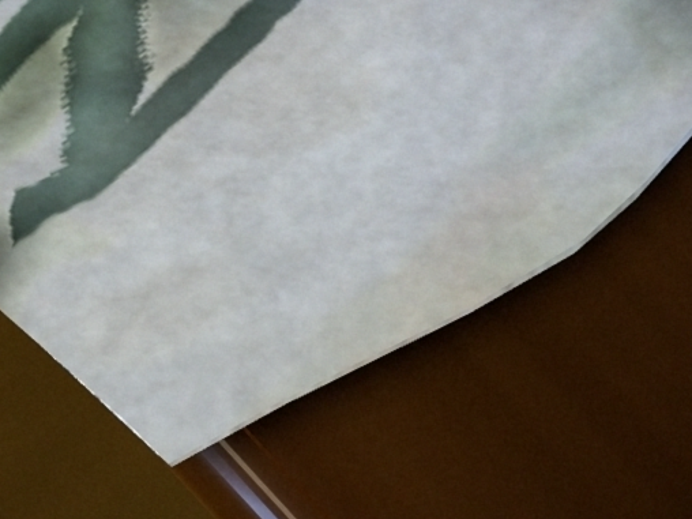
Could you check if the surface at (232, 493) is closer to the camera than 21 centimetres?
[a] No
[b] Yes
a
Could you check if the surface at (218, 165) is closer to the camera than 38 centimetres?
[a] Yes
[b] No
b
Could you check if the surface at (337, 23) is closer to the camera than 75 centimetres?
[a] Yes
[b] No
a
